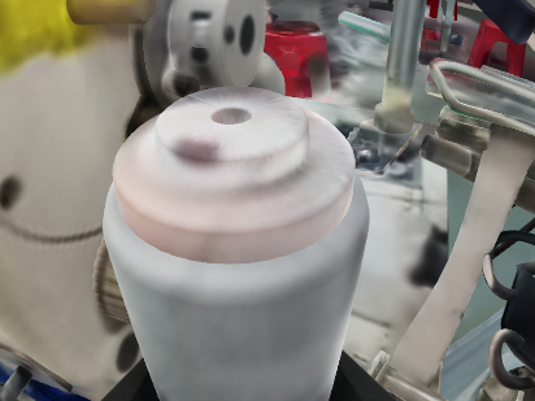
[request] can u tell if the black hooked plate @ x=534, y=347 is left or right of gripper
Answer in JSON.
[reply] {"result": "right"}
